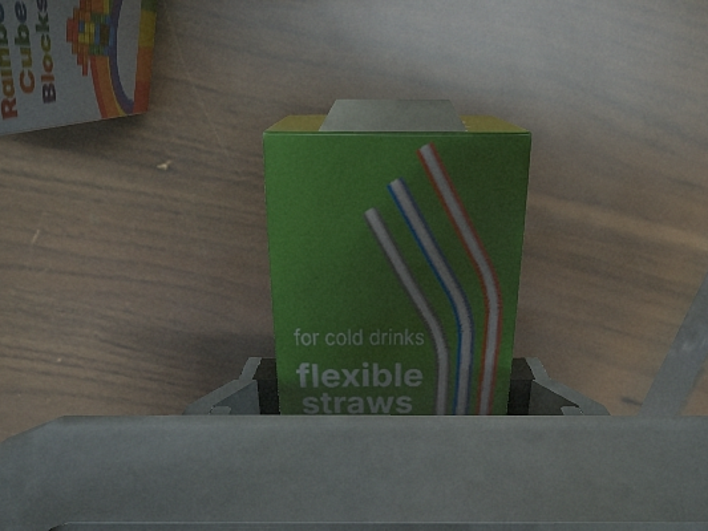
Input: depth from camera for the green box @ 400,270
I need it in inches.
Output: 6.2in
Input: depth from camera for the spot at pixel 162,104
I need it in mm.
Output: 210mm
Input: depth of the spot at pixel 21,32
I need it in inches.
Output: 5.1in
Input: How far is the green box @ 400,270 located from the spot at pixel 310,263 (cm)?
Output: 2.7cm
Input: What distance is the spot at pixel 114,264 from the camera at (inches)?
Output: 9.2in
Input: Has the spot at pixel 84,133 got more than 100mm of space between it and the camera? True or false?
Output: true
